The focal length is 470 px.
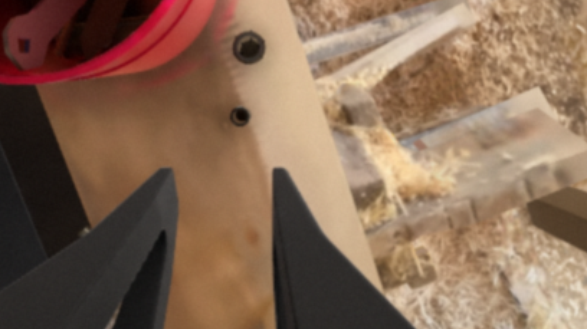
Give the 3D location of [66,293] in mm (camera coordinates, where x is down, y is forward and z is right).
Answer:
(17, 63, -31)

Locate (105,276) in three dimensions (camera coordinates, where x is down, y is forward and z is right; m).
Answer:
(0.017, 0.069, -0.028)

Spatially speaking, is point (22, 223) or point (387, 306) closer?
point (387, 306)

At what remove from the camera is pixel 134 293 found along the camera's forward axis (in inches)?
3.90

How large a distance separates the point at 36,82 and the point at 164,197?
0.226ft

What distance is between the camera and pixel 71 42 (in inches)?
8.18

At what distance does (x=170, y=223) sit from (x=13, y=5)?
0.17 m

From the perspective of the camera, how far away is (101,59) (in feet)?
0.45

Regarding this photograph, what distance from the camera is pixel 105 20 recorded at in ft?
0.67

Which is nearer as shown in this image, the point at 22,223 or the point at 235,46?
the point at 235,46

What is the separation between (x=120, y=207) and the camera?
8.8 centimetres

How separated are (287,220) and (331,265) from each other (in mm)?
16

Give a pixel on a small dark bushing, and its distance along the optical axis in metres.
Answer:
(261, 53), 0.215 metres

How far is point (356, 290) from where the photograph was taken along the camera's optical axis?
65 mm

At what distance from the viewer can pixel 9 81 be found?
13.6 centimetres

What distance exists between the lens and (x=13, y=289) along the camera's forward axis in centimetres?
6.3

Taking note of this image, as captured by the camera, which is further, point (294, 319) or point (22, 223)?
point (22, 223)
